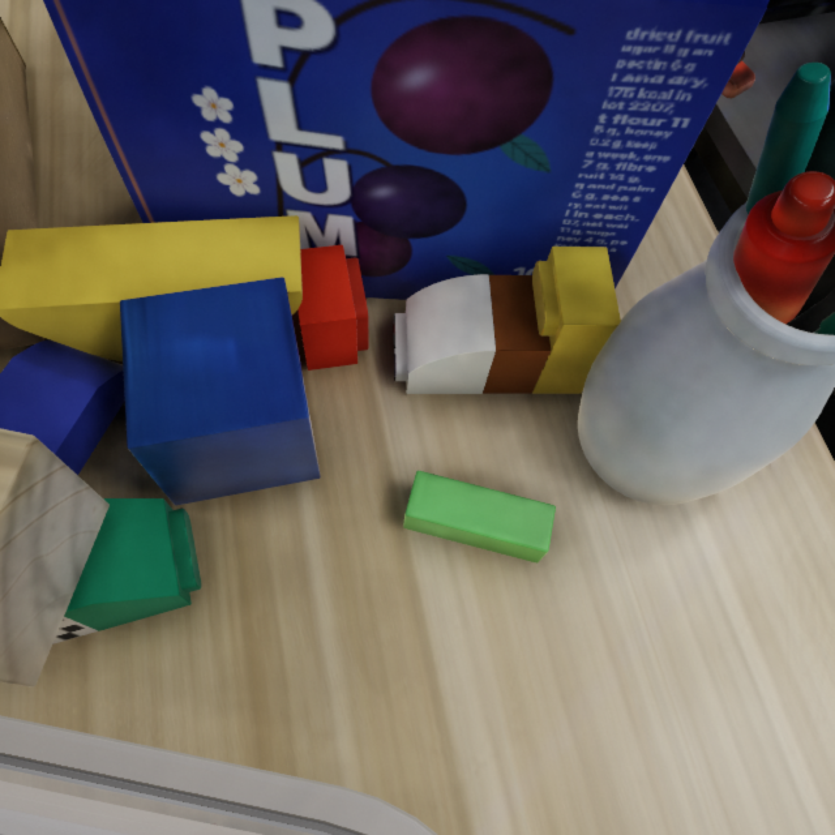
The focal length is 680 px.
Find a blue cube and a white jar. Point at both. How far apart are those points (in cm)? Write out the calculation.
Blue cube: pixel (223, 429), depth ≈ 19.3 cm
White jar: pixel (748, 388), depth ≈ 17.7 cm
Gap in the image plane ≈ 14.0 cm
Depth gap = 19.3 − 17.7 = 1.6 cm
Distance = √(gap in the image plane² + depth gap²) = √(14.0² + 1.6²) = 14.1 cm
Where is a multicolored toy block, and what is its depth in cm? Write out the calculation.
Pixel: (462, 318)
Opposite edges: (394, 320), (620, 320)
Span in the image = 620 − 394 = 226 px
Real span ≈ 8.3 cm
Distance = focal length × real span / span in the image = 680 × 8.3 / 226 = 25.0 cm
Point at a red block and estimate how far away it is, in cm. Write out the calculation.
Pixel: (325, 322)
Opposite edges: (324, 246), (340, 366)
Span in the image = √((340 − 324)² + (366 − 246)²) = 121 px
Real span ≈ 4.4 cm
Distance = focal length × real span / span in the image = 680 × 4.4 / 121 = 24.7 cm
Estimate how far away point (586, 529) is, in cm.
24.0
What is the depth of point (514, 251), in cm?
24.8
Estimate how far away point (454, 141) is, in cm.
20.9
